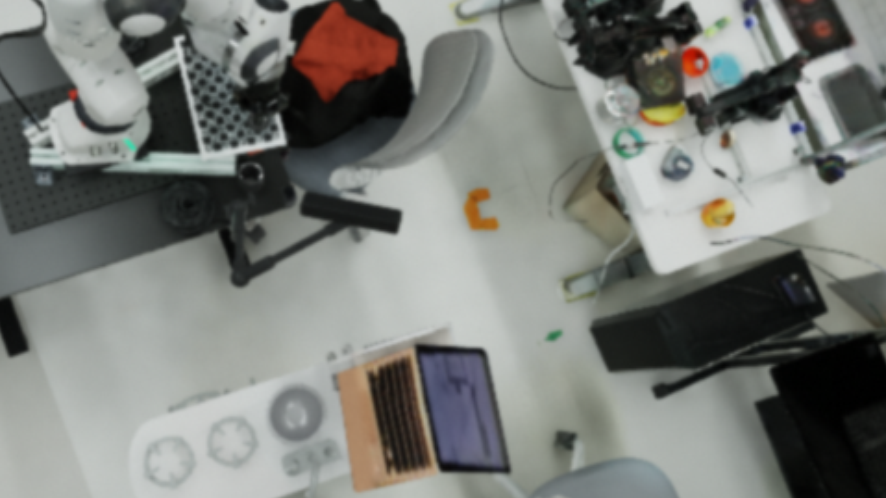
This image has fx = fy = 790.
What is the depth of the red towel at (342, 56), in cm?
201.2
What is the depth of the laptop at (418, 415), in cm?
177.4
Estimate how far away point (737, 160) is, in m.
2.255
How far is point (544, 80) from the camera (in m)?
2.931
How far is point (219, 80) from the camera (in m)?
1.875
